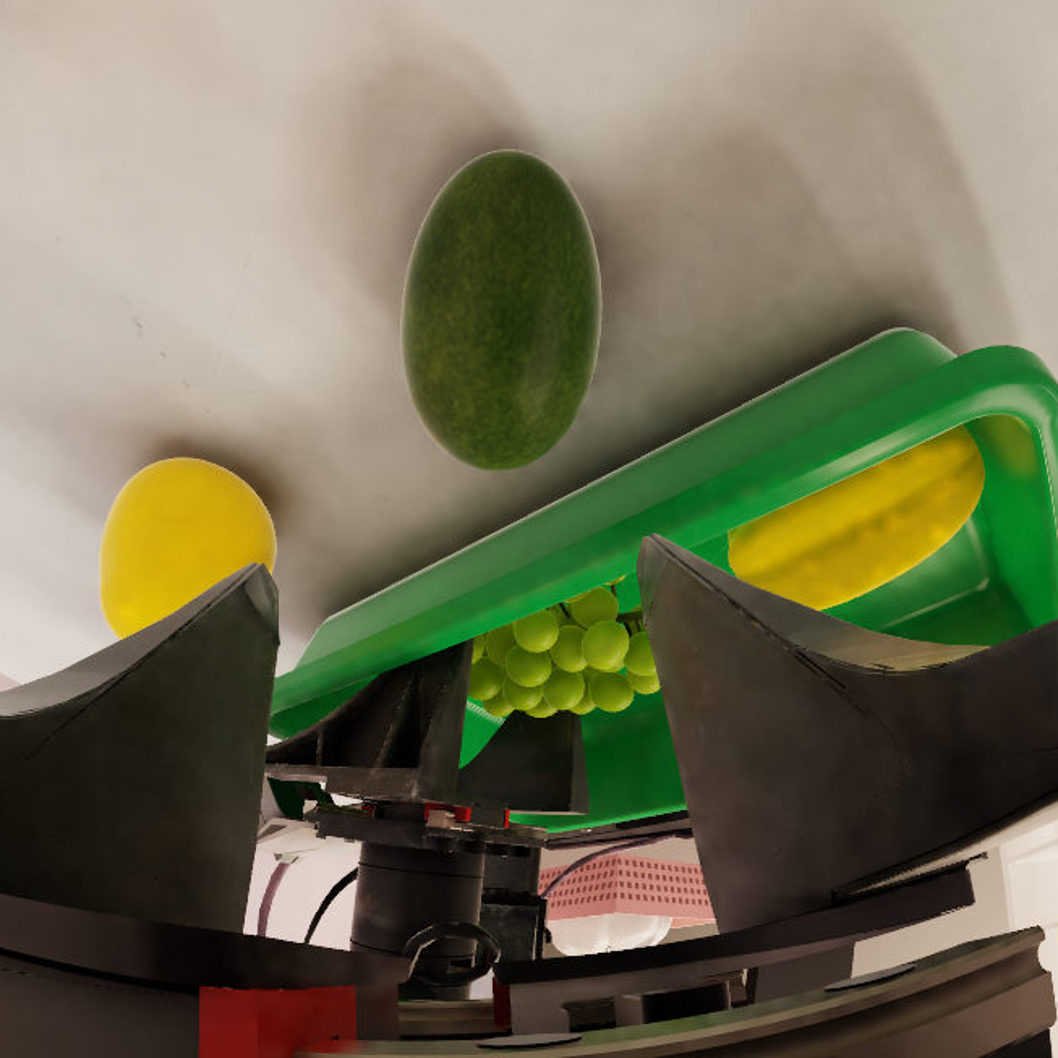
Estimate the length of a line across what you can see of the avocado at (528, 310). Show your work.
True span ≈ 5.2 cm
Edge pixels: (402, 310), (600, 310)
Span in the image = 600 - 402 = 198 px
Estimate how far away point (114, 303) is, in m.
0.225
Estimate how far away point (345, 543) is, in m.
0.327
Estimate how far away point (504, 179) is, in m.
0.148
